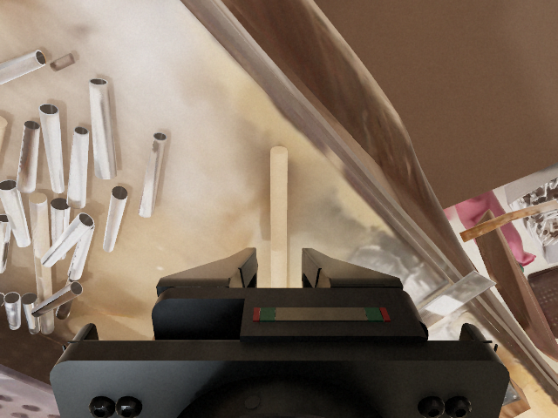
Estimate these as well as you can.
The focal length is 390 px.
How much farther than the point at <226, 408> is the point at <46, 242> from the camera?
The point at <46, 242> is 119 mm farther back.
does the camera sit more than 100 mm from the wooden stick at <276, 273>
Yes.
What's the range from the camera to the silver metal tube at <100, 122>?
It's about 156 mm away.
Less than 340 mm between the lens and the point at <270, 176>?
Yes.
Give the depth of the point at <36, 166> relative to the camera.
173 mm.
